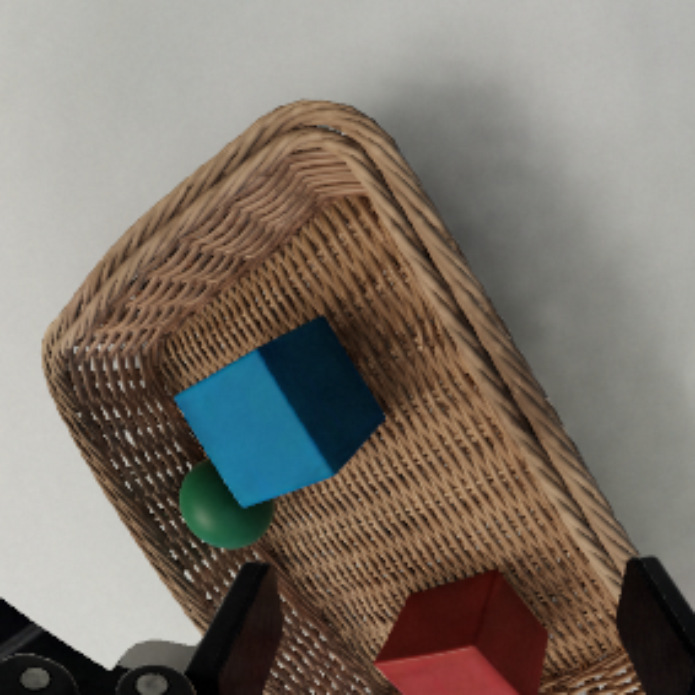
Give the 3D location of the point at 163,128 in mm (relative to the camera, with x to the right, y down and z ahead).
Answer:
(-93, -100, 242)

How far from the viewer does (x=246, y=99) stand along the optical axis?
0.22 m

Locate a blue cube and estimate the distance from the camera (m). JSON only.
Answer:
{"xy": [295, 440], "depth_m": 0.184}

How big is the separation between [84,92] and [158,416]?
17.9cm

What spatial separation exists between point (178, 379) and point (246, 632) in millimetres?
194

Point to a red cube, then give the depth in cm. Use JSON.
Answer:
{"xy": [453, 654], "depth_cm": 19.1}

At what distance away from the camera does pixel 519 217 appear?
187 mm

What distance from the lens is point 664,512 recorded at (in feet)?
0.65

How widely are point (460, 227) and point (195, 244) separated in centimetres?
9.8

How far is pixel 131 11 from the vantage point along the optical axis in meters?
0.23

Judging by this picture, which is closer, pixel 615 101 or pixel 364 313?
pixel 615 101

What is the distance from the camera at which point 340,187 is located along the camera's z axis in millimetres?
187

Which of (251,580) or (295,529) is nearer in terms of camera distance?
(251,580)

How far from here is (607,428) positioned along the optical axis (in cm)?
19.7

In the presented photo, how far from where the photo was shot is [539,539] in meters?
0.22

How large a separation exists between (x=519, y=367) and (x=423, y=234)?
44 millimetres

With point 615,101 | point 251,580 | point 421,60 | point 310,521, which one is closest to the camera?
point 251,580

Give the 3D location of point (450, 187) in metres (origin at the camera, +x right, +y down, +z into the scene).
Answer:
(0.038, -0.059, 0.194)

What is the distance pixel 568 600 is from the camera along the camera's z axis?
22.6cm
